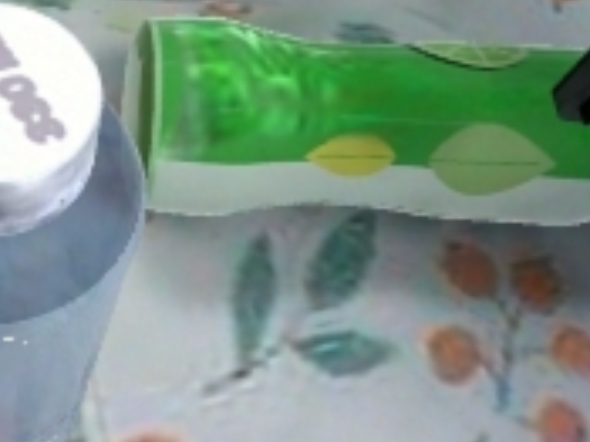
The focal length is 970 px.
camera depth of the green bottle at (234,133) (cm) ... 28.1
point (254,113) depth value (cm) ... 28.2
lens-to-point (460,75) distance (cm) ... 30.7
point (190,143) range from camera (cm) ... 27.9
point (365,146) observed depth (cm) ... 29.9
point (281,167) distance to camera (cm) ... 29.3
